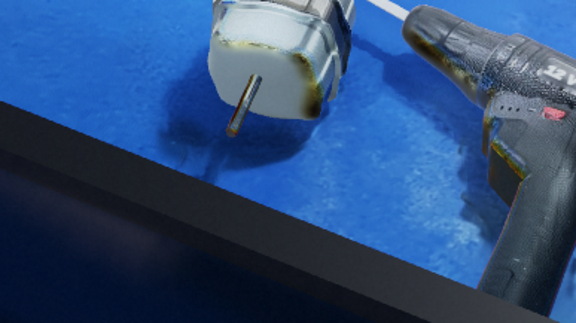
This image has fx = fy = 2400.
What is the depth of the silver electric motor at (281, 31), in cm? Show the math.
Real size ≈ 9.1 cm
Edge pixels: (208, 52), (355, 11)
Size in pixels = √((355 - 208)² + (52 - 11)²) = 153 px
Distance = focal length × real size / size in pixels = 2400 × 9.1 / 153 = 142.7 cm
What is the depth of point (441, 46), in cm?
136.9
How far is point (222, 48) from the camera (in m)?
1.347
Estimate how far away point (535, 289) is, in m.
1.236
